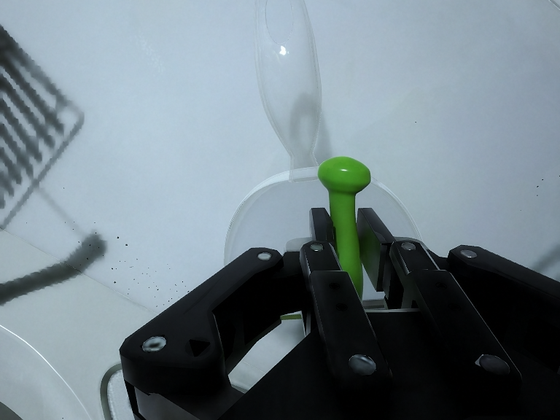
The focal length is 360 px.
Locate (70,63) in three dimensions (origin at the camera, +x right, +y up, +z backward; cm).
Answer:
(-17.0, 11.9, -29.4)

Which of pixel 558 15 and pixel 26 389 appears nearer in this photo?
pixel 558 15

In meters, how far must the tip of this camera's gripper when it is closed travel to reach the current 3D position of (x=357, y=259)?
0.017

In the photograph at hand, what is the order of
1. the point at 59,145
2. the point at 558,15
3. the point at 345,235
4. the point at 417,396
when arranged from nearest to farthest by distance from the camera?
the point at 417,396 < the point at 345,235 < the point at 558,15 < the point at 59,145

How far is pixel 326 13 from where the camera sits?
0.265 metres

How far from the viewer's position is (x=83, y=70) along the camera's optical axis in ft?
0.971

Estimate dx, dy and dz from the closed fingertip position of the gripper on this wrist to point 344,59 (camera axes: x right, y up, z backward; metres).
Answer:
(0.020, 0.123, -0.105)

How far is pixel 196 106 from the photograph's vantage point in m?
0.301

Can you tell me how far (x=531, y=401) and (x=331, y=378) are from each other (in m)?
0.039

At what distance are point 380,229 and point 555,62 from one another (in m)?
0.231

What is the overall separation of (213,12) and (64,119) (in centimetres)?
16.0

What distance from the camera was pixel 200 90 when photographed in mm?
295

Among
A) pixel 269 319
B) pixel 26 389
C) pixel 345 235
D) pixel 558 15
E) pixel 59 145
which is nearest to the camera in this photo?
pixel 269 319

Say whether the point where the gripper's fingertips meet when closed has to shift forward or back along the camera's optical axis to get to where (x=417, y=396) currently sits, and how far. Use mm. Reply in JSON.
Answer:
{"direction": "back", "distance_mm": 99}

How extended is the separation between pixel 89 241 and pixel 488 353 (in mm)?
374

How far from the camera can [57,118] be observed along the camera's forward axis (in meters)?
0.315

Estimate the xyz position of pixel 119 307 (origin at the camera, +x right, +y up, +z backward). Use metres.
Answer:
(-0.170, -0.103, -0.383)

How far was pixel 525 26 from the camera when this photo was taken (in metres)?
0.257

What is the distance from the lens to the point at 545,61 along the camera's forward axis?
0.264m

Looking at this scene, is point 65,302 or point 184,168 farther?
point 65,302

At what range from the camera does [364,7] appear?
0.261 meters

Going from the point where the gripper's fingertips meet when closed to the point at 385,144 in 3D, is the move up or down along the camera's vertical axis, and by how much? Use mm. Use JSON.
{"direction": "up", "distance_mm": 62}

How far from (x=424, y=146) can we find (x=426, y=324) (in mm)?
235

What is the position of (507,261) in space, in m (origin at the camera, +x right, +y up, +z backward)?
(0.073, -0.016, -0.116)

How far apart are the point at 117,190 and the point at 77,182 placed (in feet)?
0.126

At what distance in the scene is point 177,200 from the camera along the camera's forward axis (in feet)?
1.108
